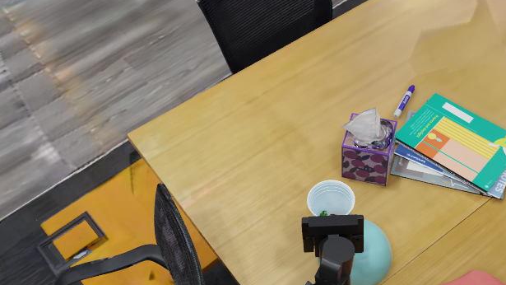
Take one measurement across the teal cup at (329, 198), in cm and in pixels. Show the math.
Real span ≈ 9.6 cm
Edge pixels: (307, 198), (354, 198)
Span in the image = 354 - 307 = 47 px
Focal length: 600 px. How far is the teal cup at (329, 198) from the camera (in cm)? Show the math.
Depth = focal length * real span / span in the image = 600 * 9.6 / 47 = 122.6 cm
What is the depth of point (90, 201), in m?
2.370
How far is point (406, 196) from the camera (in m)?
1.460
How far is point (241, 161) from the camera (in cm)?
154.4
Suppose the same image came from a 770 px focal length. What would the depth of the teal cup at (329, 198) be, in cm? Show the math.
Depth = focal length * real span / span in the image = 770 * 9.6 / 47 = 157.3 cm
